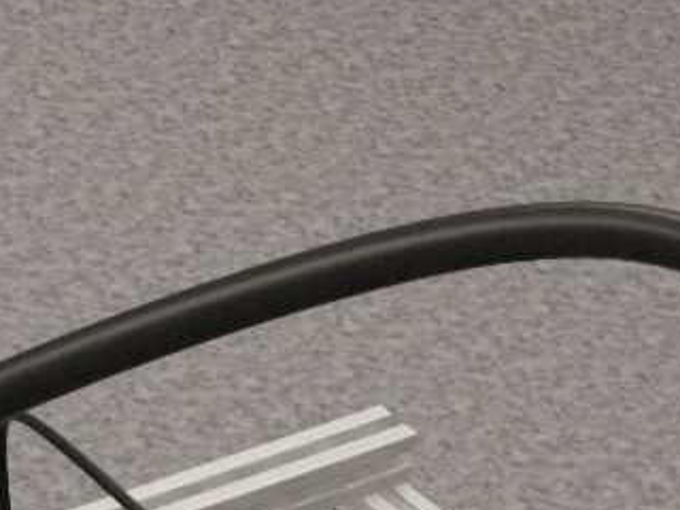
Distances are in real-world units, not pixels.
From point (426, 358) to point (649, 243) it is 1.87 m.
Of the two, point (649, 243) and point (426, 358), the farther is point (426, 358).
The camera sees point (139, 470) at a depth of 2.62 m.
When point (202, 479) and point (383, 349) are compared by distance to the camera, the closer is point (202, 479).
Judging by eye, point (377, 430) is 1.51 m from the camera.
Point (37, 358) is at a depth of 0.93 m.
